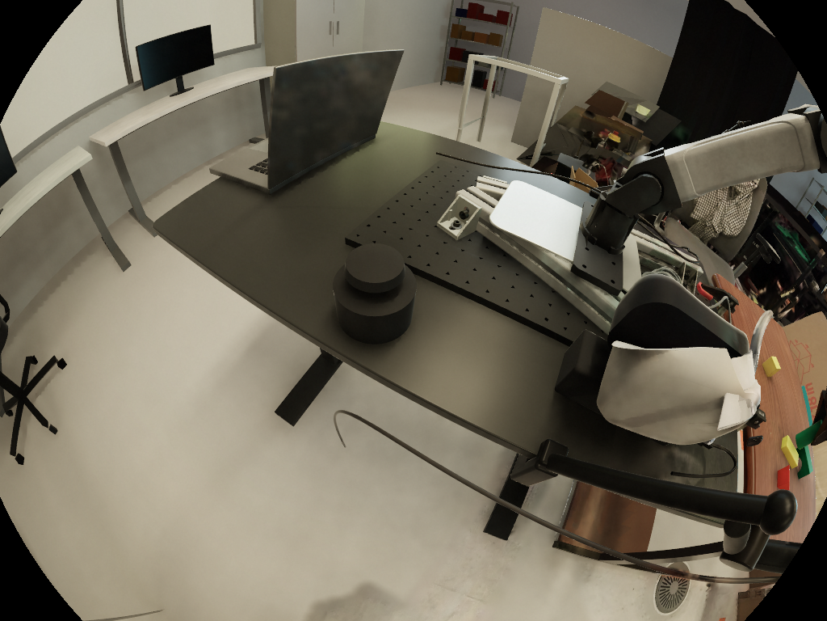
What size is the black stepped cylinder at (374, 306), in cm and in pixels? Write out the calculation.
Physical size ≈ 9.6 cm
Edge pixels: (374, 243), (374, 344)
Size in the image = 344 − 243 = 101 px
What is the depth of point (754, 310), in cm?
43.2
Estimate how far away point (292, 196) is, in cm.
45.7
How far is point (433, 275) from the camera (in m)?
0.36
